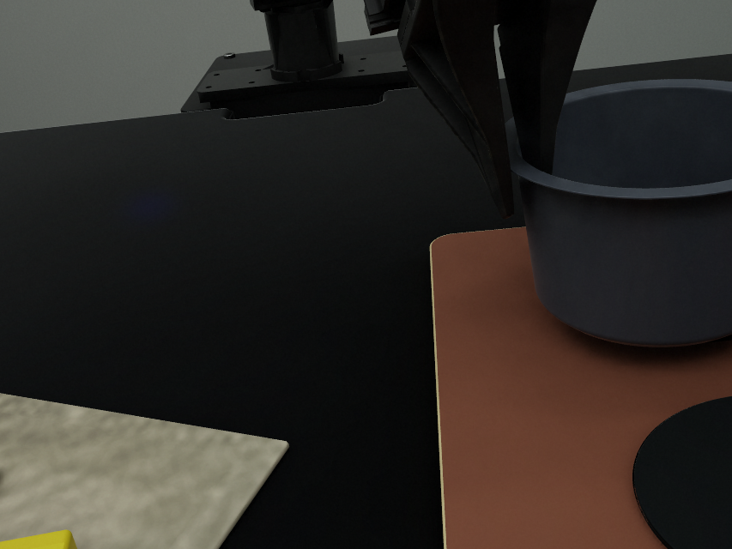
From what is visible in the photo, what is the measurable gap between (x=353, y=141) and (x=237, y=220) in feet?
0.48

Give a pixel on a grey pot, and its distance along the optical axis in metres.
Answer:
[631,250], 0.341 metres

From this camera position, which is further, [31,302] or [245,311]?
[31,302]

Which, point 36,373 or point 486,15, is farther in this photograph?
point 36,373

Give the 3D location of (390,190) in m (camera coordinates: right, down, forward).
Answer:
(0.016, -0.055, 0.600)

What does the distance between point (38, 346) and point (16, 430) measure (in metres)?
0.08

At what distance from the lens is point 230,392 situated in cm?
41.6

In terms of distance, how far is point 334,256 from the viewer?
52.6 cm

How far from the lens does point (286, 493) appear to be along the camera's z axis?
0.35 metres

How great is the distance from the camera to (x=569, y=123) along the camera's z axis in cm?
42.1

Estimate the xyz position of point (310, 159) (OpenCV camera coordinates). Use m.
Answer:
(-0.041, -0.085, 0.671)

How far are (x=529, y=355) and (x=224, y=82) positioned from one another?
534 mm

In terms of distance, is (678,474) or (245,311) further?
(245,311)

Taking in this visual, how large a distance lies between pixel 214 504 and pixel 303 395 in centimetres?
7.6

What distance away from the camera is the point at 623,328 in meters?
0.36

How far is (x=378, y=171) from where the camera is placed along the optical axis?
0.63 metres

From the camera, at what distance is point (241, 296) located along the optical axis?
0.50 m

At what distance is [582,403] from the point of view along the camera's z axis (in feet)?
1.18
